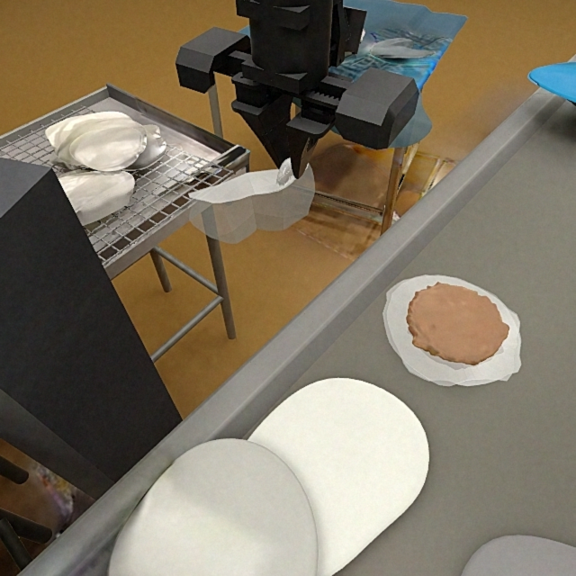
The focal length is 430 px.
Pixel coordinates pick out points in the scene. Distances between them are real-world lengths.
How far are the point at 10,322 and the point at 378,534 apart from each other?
31.8cm

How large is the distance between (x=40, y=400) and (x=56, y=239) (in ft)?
0.466

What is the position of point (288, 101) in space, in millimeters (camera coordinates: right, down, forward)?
(0, -157, 361)

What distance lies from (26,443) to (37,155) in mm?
623

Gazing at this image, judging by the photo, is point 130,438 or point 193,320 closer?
point 130,438

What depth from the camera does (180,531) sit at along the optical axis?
30.7 centimetres

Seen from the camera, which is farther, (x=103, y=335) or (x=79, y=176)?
(x=79, y=176)

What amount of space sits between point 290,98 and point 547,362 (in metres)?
0.344

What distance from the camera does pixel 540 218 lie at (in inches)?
21.33

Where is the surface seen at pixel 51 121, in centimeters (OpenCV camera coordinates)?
(-51.9, -36.5, 94.6)

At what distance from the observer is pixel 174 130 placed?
933 mm

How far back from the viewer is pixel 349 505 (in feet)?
1.077

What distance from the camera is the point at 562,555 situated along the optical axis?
0.304 m

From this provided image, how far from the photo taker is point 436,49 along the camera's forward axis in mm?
1366

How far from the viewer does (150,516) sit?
1.030ft

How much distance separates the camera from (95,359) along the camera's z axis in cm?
44.5

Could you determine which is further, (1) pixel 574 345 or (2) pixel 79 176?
(2) pixel 79 176
